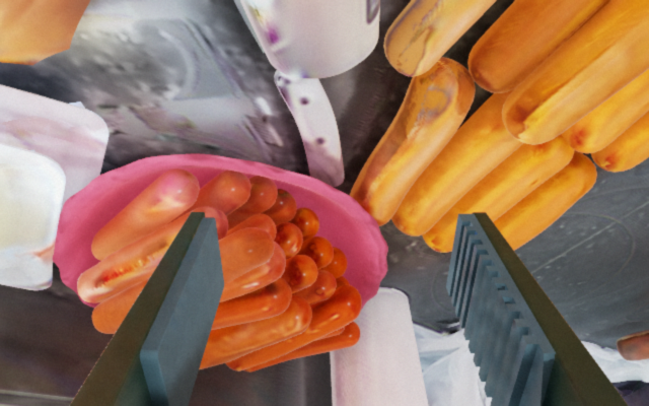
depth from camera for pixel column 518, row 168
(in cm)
26.3 cm
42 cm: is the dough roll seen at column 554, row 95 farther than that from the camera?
no
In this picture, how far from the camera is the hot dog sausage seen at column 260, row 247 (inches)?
9.0 in
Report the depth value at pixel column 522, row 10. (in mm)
195 mm
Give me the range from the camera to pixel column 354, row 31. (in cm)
16.9 cm
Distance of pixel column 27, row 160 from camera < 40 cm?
yes
